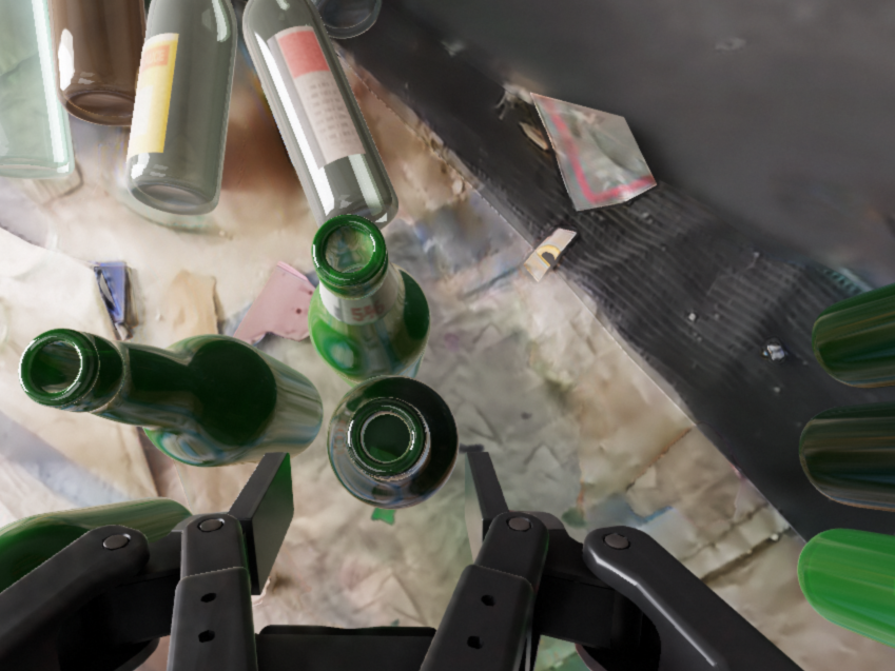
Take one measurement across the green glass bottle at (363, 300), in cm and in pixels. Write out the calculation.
Physical size ≈ 6.2 cm
Endpoints: (311, 300), (427, 300)
Apparent size = 427 - 311 = 116 px
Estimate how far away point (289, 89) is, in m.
0.41
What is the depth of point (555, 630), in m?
0.11
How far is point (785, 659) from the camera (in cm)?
7.7
